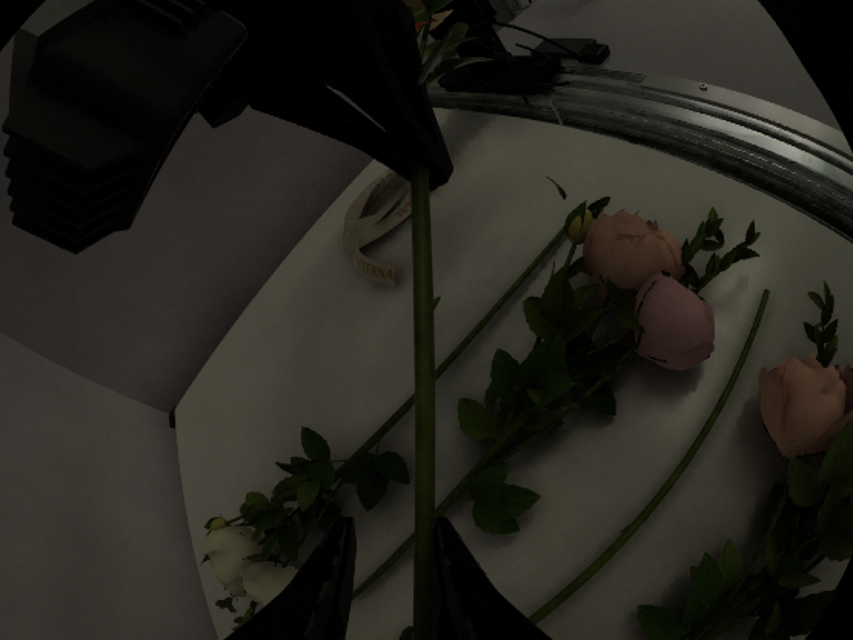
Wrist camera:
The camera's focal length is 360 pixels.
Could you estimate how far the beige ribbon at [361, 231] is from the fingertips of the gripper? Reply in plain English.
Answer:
The distance from the fingertips to the beige ribbon is 38.1 cm.
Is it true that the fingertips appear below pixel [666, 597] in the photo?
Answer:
No.
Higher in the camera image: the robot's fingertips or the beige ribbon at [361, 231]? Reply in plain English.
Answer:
The beige ribbon at [361, 231] is higher in the camera image.
